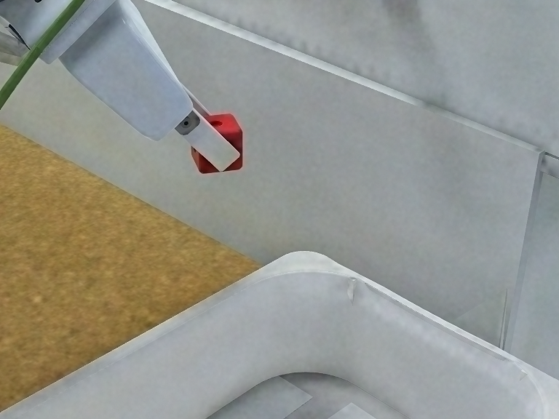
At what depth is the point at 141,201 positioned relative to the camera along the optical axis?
3.901ft

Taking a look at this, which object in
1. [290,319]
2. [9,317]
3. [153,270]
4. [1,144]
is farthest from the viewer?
[1,144]

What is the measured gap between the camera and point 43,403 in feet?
2.492

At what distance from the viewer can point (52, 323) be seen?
100.4 centimetres

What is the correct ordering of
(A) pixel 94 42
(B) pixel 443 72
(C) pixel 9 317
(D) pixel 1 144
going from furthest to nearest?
1. (D) pixel 1 144
2. (C) pixel 9 317
3. (B) pixel 443 72
4. (A) pixel 94 42

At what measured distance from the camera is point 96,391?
793 millimetres

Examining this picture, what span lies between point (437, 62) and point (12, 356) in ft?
1.474

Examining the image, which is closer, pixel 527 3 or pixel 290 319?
pixel 527 3

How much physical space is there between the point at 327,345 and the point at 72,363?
0.225m

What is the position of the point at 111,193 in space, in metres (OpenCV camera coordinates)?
(-0.185, -0.018, 1.205)

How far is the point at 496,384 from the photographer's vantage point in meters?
0.822

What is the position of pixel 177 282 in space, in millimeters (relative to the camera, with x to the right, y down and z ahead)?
(-99, 71, 1059)

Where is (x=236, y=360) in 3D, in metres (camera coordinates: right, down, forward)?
(-0.035, 0.124, 0.898)

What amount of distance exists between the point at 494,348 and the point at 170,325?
0.245m

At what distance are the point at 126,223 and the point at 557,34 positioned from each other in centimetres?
54.7

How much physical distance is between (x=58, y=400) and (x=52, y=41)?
26.2 cm

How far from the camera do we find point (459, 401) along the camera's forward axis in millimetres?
850

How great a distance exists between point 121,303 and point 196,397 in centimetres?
18.6

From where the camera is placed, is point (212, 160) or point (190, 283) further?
point (190, 283)

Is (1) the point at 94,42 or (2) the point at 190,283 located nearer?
(1) the point at 94,42

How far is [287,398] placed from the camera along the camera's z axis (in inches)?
35.91

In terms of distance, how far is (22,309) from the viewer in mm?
1022

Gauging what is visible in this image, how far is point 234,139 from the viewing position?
80.3 centimetres
